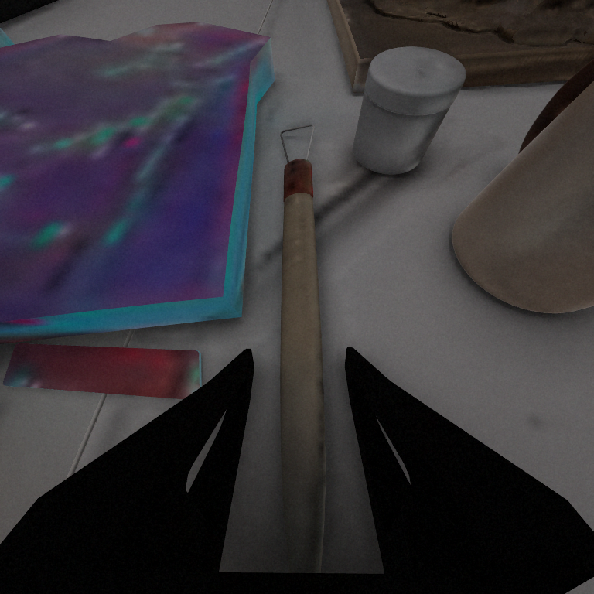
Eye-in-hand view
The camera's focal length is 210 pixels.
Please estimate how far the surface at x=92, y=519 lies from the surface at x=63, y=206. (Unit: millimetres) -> 168 millimetres
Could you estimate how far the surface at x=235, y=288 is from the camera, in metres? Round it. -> 0.12 metres
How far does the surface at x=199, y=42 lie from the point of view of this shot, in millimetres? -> 205 millimetres
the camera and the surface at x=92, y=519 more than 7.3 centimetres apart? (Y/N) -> N
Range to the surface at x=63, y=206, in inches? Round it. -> 5 inches
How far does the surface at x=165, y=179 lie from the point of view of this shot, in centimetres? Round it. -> 13 centimetres
